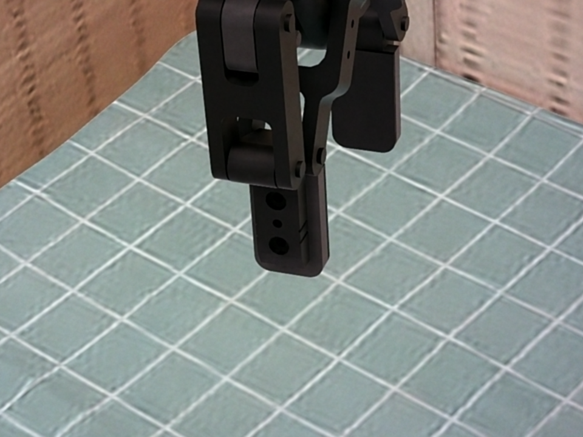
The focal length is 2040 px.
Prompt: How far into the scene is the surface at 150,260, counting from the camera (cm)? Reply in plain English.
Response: In camera coordinates, the surface at 150,260 has a depth of 117.8 cm.

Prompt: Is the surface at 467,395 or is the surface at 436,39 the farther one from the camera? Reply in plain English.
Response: Seen from the camera, of the surface at 467,395 and the surface at 436,39 the further one is the surface at 436,39.

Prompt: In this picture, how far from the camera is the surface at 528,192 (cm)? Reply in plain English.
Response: In this image, the depth of the surface at 528,192 is roughly 120.4 cm.

